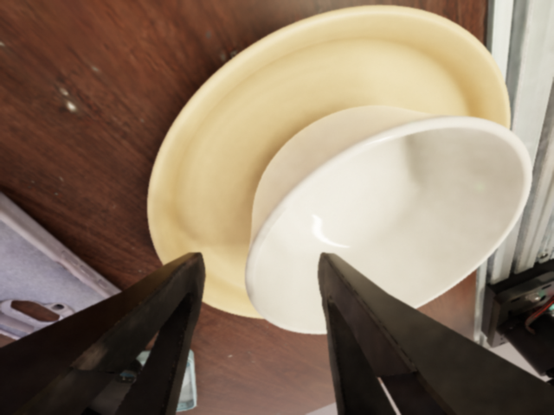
Prompt: Find the distance between the white bowl at [411, 196] and the camera.
(A) 11.0 inches (B) 3.1 inches (C) 5.9 inches (D) 1.7 inches
Response: (C) 5.9 inches

Prompt: Looking at this photo, is point [419, 289] farther from the camera than point [183, 76]?
(A) No (B) Yes
Response: (B) Yes

Prompt: I want to know how far point [74, 156] is from the camera.
(A) 8.9 inches (B) 2.6 inches (C) 16.5 inches (D) 4.8 inches
Response: (D) 4.8 inches

Prompt: From the camera's viewpoint, is point [13, 126] closer in than point [53, 345]?
(A) Yes (B) No
Response: (B) No

Prompt: Straight-line distance, point [419, 289] to the white bowl at [411, 196]?
(A) 3.6 inches (B) 2.1 inches
Response: (B) 2.1 inches

Prompt: What distance separates point [125, 180] from the camera?
(A) 3.5 inches (B) 5.3 inches
Response: (B) 5.3 inches

Prompt: In this picture, how far from the camera is point [505, 112]?
(A) 3.1 inches (B) 4.8 inches (C) 1.3 inches (D) 2.0 inches
Response: (B) 4.8 inches

